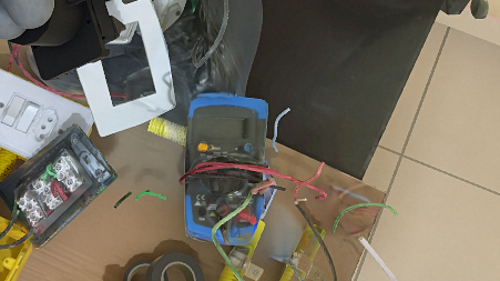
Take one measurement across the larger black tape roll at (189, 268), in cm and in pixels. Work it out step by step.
Real size ≈ 4.8 cm
Edge pixels: (149, 266), (199, 266)
Apparent size = 199 − 149 = 50 px
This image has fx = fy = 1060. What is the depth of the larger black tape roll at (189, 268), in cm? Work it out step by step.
Depth = focal length × real size ÷ apparent size = 1060 × 4.8 ÷ 50 = 101.8 cm
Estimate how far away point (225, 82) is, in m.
1.02
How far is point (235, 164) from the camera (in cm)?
97.9
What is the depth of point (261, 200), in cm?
98.8
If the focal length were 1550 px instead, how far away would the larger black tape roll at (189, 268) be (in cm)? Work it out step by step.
Depth = focal length × real size ÷ apparent size = 1550 × 4.8 ÷ 50 = 148.8 cm
